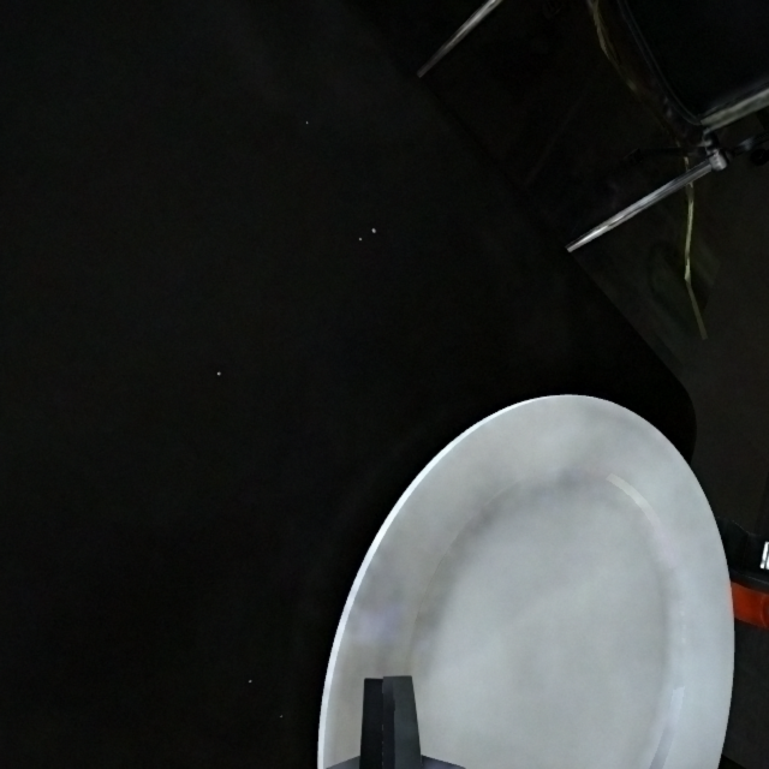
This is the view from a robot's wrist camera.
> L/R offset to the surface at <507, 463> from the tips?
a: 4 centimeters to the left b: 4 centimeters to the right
b
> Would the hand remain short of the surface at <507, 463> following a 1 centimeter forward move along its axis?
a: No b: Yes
b
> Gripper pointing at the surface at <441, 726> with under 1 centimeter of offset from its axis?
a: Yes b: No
b
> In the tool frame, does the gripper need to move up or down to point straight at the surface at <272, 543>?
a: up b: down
a
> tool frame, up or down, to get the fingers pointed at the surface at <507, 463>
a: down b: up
b
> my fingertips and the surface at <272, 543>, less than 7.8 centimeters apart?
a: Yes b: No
a
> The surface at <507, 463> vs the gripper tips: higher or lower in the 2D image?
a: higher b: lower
a
